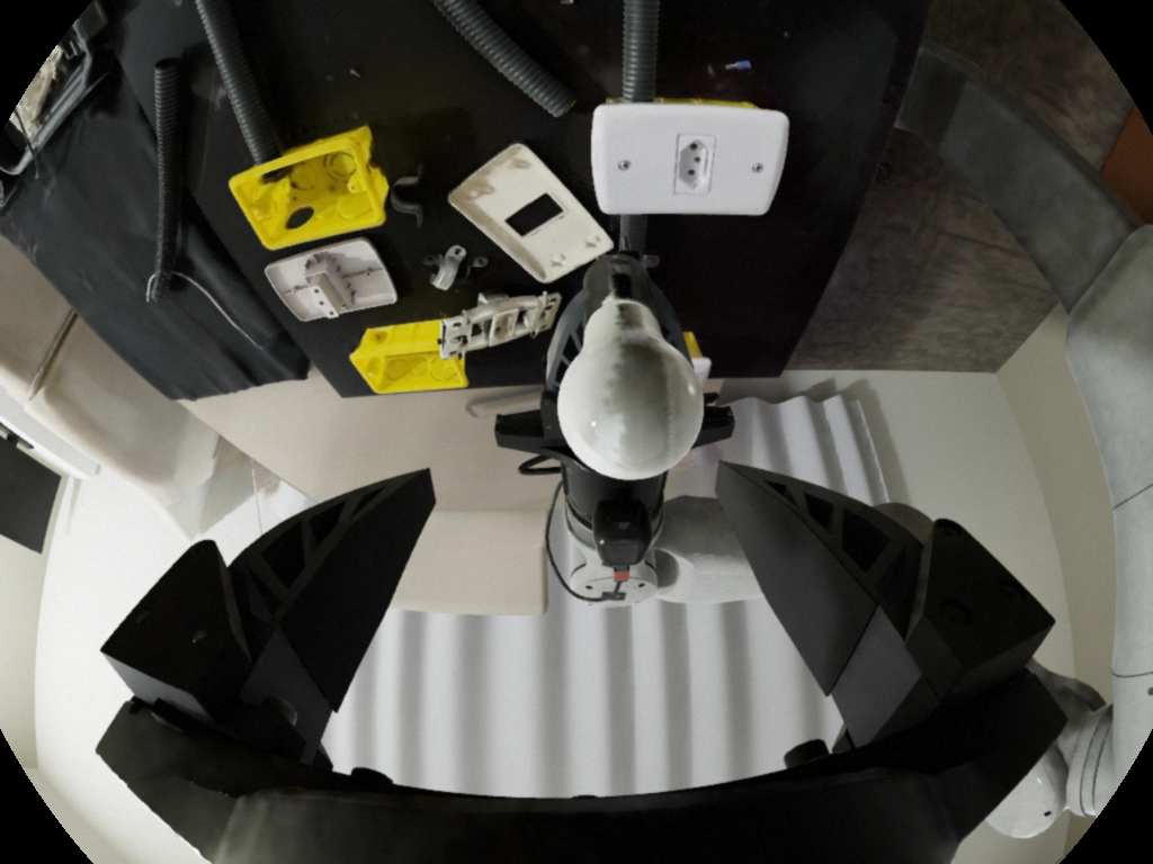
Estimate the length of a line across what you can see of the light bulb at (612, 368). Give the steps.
Physical size ~ 4.7 cm
Edges: (558, 394), (668, 343)
Size in pixels = sqrt((668 - 558)**2 + (394 - 343)**2) = 121 px
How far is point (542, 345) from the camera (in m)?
0.458
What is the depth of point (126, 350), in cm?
41.7
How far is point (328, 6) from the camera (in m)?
0.148
